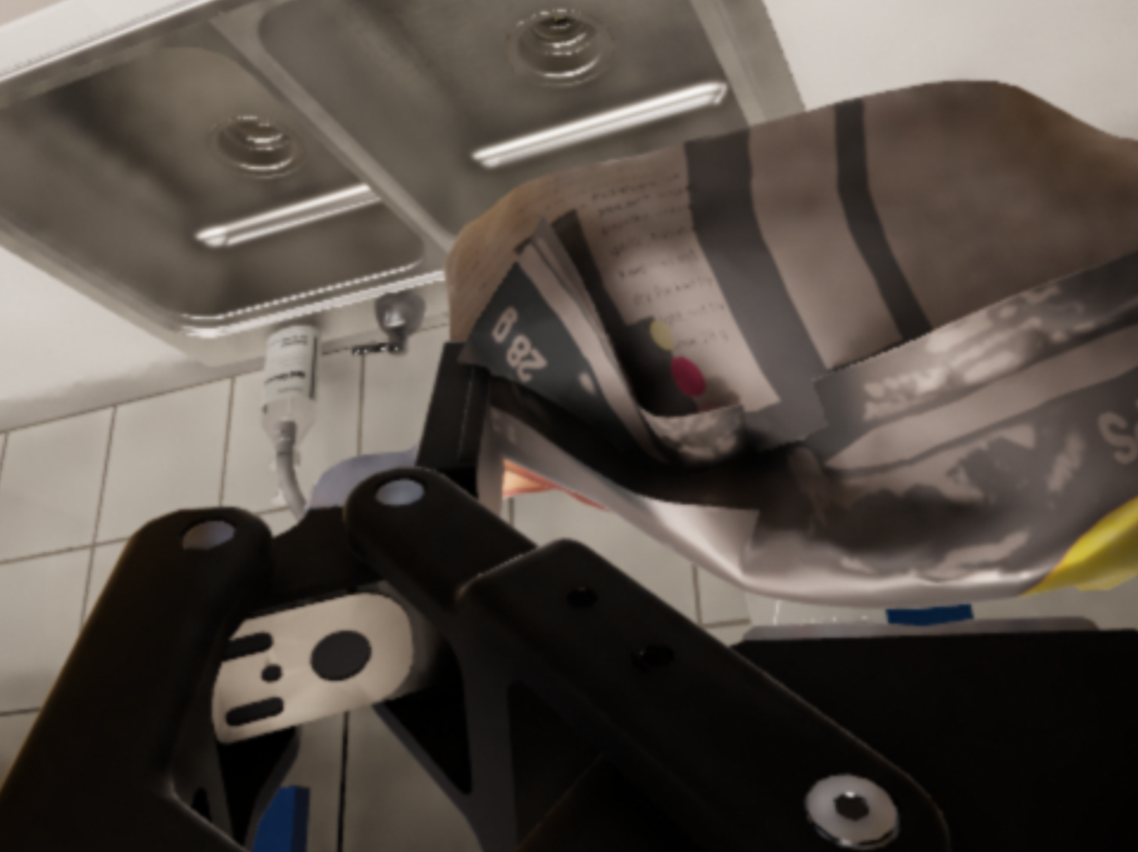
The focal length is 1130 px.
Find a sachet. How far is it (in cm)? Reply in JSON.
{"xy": [974, 422], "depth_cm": 12.3}
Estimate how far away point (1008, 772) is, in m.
0.080
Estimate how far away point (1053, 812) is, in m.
0.077
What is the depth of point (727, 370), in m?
0.140
